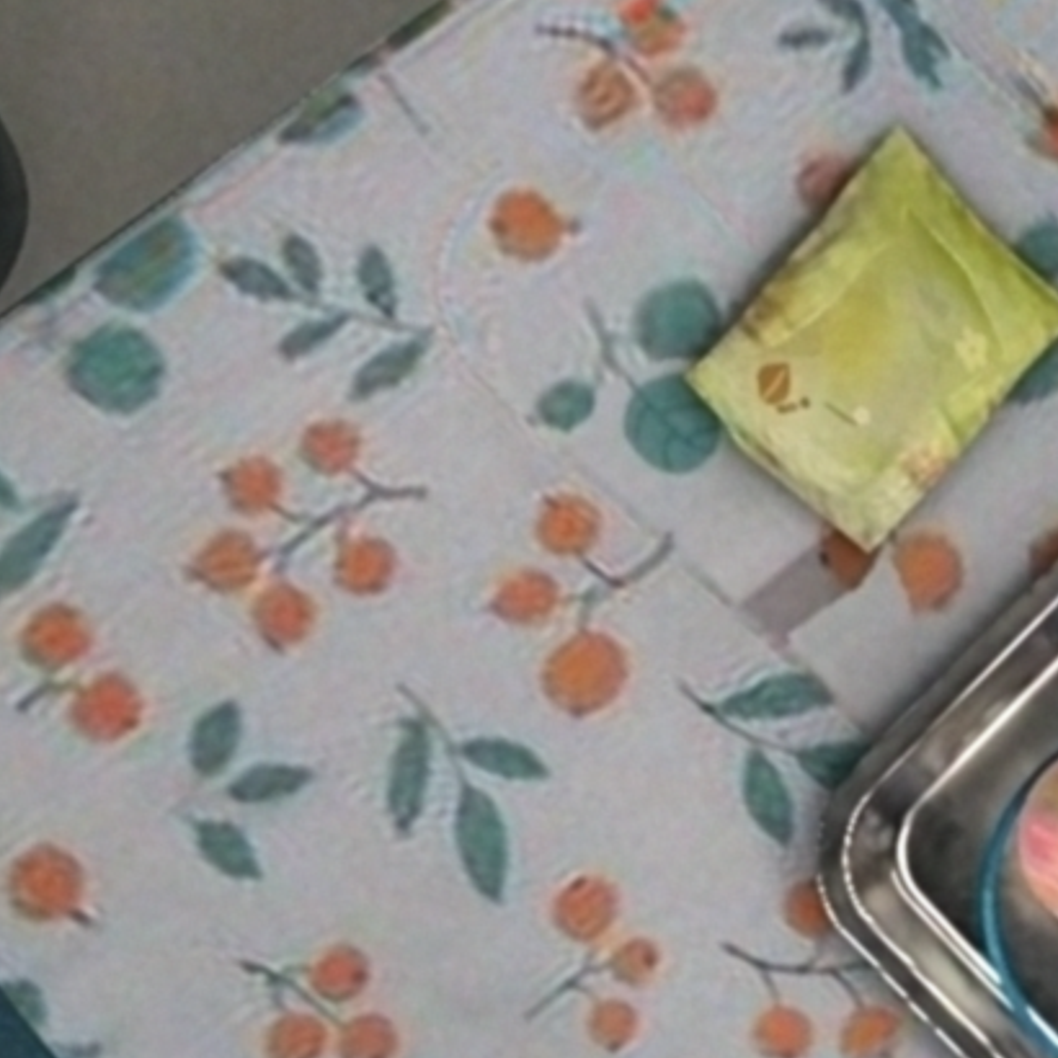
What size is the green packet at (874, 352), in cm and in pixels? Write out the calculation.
Physical size ≈ 11.6 cm
Edge pixels: (771, 473), (982, 226)
Size in pixels = √((982 − 771)² + (473 − 226)²) = 325 px
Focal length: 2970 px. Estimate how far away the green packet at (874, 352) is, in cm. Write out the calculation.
Depth = focal length × physical size / size in pixels = 2970 × 11.6 / 325 = 106.0 cm
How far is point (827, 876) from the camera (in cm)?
100.1
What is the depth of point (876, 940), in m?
0.999
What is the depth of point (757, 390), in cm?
102.6
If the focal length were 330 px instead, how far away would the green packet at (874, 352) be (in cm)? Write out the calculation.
Depth = focal length × physical size / size in pixels = 330 × 11.6 / 325 = 11.8 cm
